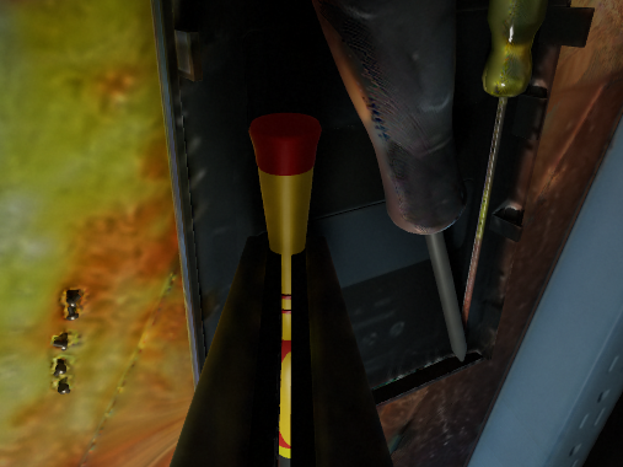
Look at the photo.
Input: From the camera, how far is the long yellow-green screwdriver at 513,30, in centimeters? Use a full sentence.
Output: By my estimate, the long yellow-green screwdriver at 513,30 is 14.4 centimetres from the camera.
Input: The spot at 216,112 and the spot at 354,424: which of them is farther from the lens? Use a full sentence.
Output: Between the spot at 216,112 and the spot at 354,424, the object deeper in the scene is the spot at 216,112.
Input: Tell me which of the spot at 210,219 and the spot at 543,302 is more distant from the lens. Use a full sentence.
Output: Between the spot at 543,302 and the spot at 210,219, the one that lies farther from the camera is the spot at 543,302.
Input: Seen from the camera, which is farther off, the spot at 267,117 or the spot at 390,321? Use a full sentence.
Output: Of the two, the spot at 267,117 and the spot at 390,321, the farther is the spot at 390,321.
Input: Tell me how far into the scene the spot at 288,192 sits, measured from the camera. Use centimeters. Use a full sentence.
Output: The spot at 288,192 is at a depth of 9.8 centimetres.
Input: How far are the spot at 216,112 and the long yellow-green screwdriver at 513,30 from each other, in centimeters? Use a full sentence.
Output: The distance of the spot at 216,112 from the long yellow-green screwdriver at 513,30 is about 8.4 centimetres.
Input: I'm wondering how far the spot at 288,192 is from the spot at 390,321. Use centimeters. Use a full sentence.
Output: The distance from the spot at 390,321 to the spot at 288,192 is 9.8 centimetres.
